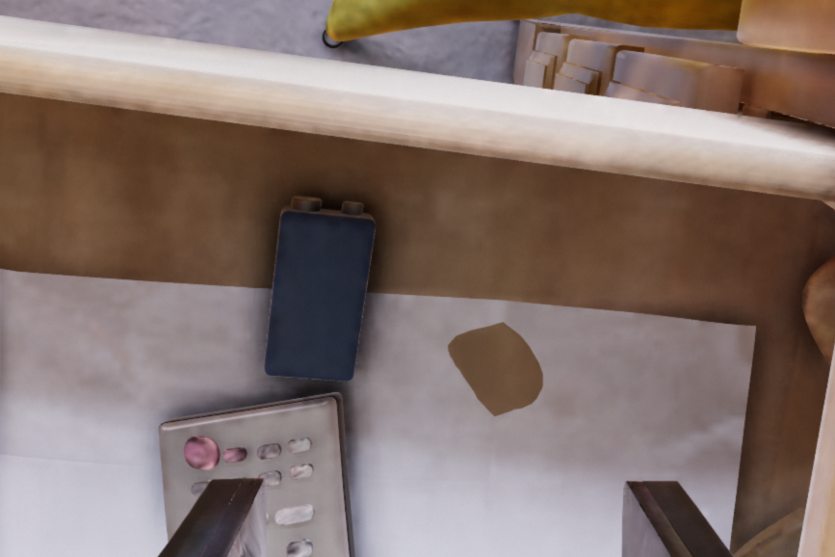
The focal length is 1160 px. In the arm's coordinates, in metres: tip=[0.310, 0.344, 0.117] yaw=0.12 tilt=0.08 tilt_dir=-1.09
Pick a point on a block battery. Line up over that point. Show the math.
Block battery: pixel (310, 261)
Where the gripper would land: (427, 265)
Offset right in the image ≈ -0.032 m
Offset up in the image ≈ 0.004 m
Image right, in the arm's axes = (cos(yaw), sin(yaw)) = (cos(0.12), sin(0.12)) = (0.993, 0.120)
Image up, in the arm's axes = (-sin(yaw), cos(yaw)) = (-0.120, 0.993)
Move = offset right · image right + offset up · image up = -0.032 · (0.993, 0.120) + 0.004 · (-0.120, 0.993) = (-0.032, 0.000) m
New position = tip + move = (0.310, 0.344) + (-0.032, 0.000) = (0.278, 0.344) m
Distance to move = √((-0.032)² + 0.000²) = 0.032 m
Already lined up (within 0.02 m)? 0.032 ≥ 0.02, so no
